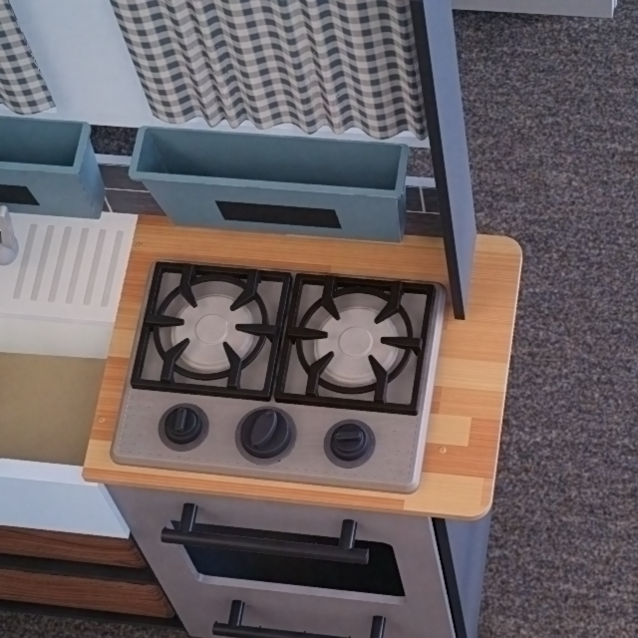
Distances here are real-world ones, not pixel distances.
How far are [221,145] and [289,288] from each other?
16.7cm

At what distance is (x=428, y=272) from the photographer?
6.471 feet

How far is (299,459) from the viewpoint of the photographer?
1889 mm

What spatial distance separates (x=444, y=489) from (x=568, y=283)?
72.9 centimetres

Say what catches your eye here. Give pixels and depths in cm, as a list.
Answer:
- knob [346,441]: 187.3 cm

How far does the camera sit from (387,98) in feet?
5.702

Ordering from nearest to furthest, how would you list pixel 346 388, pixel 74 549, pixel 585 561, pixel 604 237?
pixel 346 388 → pixel 74 549 → pixel 585 561 → pixel 604 237

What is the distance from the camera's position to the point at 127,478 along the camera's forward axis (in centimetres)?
191.4

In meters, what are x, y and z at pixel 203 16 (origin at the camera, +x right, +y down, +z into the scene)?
(-0.094, -0.248, 1.664)

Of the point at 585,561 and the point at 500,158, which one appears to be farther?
the point at 500,158

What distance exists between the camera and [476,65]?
270.2 cm

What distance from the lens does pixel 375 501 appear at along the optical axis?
1.873m

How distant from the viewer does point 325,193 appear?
5.982 ft

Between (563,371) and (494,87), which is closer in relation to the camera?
(563,371)

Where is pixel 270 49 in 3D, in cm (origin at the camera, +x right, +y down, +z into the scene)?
(-4.1, -22.6, 170.4)

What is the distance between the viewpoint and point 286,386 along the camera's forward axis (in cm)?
192.4

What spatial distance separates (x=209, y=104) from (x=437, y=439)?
0.380 meters

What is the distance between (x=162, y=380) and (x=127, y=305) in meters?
0.110
